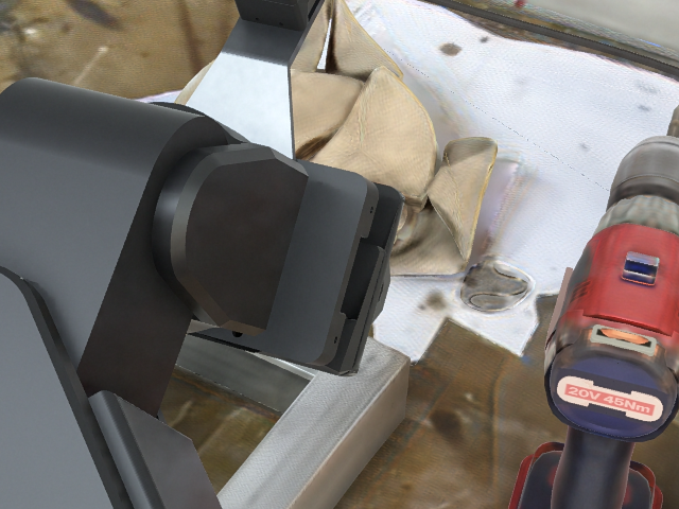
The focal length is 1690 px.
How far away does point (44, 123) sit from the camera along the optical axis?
47.6 centimetres

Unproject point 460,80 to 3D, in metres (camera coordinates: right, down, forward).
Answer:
(0.084, -0.121, 1.168)

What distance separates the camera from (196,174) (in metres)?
0.470

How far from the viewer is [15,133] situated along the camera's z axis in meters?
0.476

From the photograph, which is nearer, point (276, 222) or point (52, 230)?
point (52, 230)

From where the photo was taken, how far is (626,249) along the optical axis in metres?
0.716

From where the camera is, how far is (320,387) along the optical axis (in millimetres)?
893

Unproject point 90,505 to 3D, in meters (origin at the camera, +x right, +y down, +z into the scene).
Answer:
(-0.062, 0.063, 0.422)

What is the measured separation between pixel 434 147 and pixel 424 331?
4.35 inches

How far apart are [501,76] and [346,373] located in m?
0.627

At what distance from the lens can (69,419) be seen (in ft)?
1.414

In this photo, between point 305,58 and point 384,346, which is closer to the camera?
point 384,346

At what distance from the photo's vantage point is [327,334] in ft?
1.812

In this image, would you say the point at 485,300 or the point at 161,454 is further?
the point at 485,300

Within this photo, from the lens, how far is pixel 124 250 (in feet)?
1.499

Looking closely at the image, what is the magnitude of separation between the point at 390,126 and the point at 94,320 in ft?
1.862
